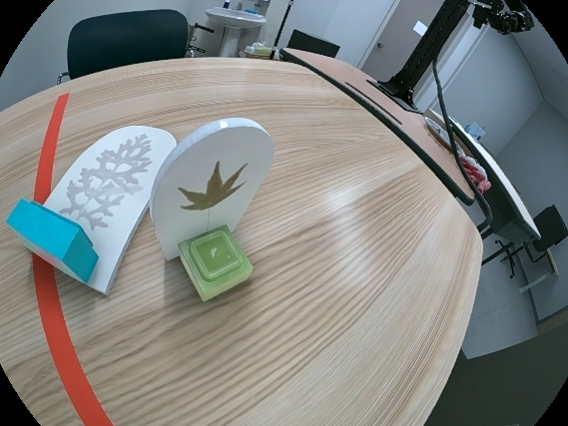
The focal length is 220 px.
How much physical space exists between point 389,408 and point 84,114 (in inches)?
16.04

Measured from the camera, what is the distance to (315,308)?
0.135 metres

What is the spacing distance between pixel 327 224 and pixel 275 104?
202mm

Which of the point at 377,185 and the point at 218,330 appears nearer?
the point at 218,330

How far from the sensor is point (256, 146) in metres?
0.084

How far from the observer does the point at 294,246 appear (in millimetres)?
159

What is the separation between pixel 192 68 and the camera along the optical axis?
11.76 inches

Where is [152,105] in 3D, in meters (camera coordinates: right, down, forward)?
(-0.155, -0.128, 0.207)

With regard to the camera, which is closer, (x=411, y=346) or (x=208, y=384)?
(x=208, y=384)

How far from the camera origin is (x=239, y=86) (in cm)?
29.5

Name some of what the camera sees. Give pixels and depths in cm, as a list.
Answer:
- small maple leaf card (205, 164): 7.5 cm
- fern-like leaf card (62, 227): 7.2 cm

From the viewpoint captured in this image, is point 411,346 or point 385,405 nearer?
point 385,405

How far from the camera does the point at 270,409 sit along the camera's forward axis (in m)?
0.088

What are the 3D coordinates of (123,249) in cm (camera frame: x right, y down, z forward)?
(-9.9, 2.2, 11.0)

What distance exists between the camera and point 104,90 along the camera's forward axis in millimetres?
202

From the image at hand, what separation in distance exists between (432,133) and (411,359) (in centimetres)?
64.4

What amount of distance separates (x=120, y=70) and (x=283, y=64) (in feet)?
1.176

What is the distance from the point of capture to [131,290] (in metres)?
0.102
